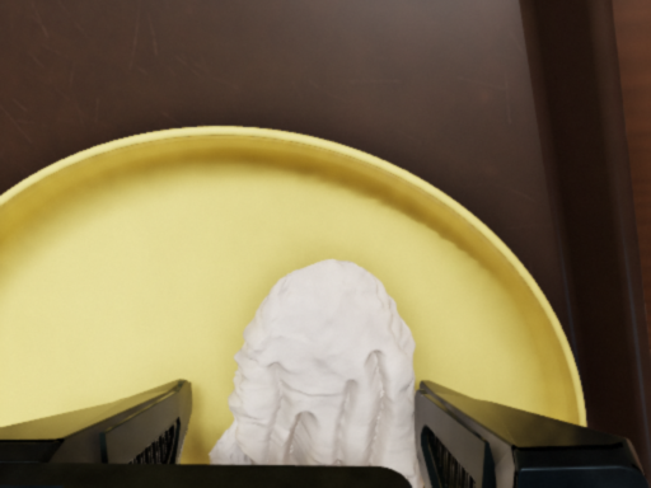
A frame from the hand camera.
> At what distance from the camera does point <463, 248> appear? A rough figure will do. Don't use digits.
Sixteen centimetres
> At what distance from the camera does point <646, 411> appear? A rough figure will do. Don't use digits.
Seventeen centimetres
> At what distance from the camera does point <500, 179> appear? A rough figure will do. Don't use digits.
Seventeen centimetres
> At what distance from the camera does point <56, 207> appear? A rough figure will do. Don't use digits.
Sixteen centimetres
